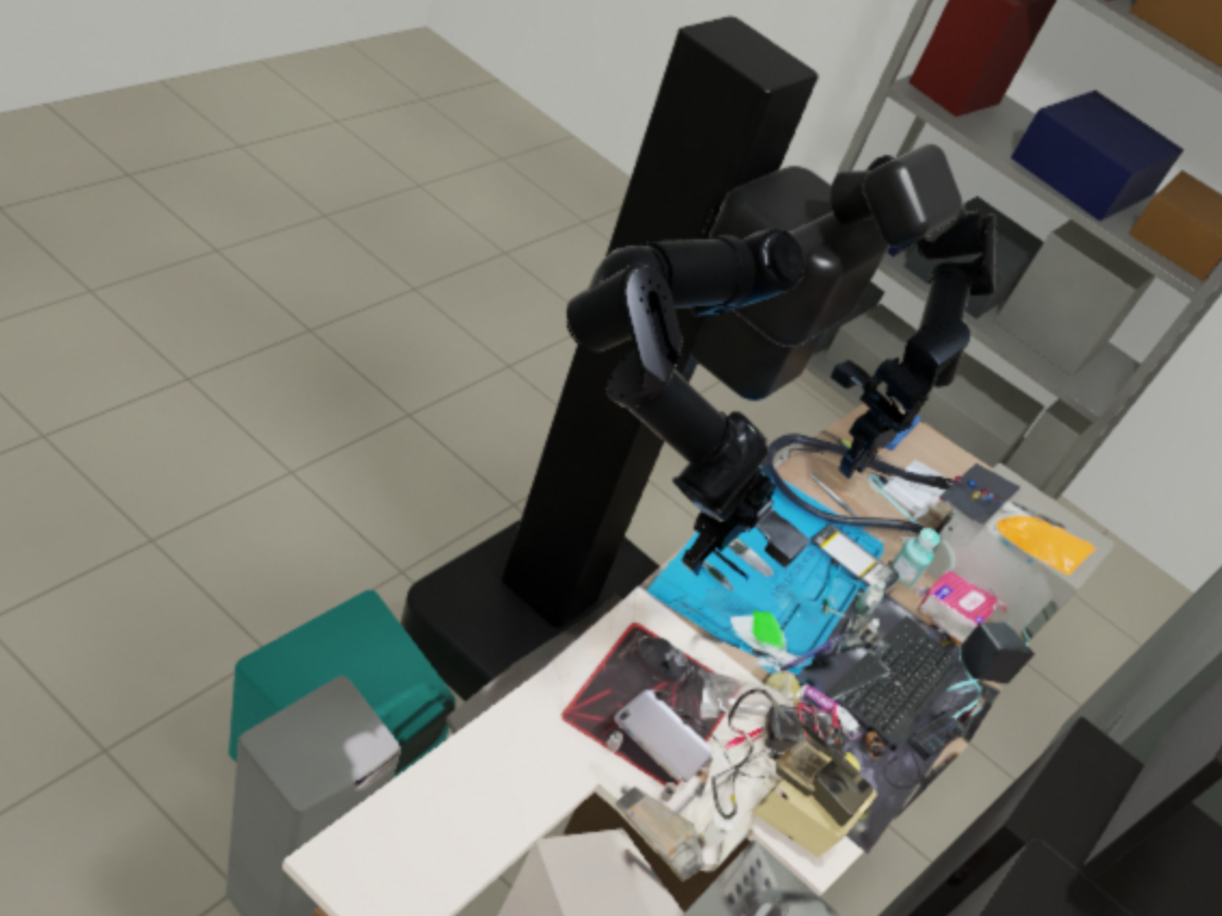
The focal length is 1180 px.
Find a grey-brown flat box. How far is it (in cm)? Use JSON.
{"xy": [684, 854], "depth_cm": 170.8}
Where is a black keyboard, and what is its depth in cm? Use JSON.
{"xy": [908, 679], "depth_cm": 205.9}
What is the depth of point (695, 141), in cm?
179.6
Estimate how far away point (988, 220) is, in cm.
215.6
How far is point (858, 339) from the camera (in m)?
3.678
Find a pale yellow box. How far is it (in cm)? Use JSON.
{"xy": [817, 822], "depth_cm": 173.0}
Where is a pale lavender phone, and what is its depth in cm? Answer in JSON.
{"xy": [673, 748], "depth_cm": 177.5}
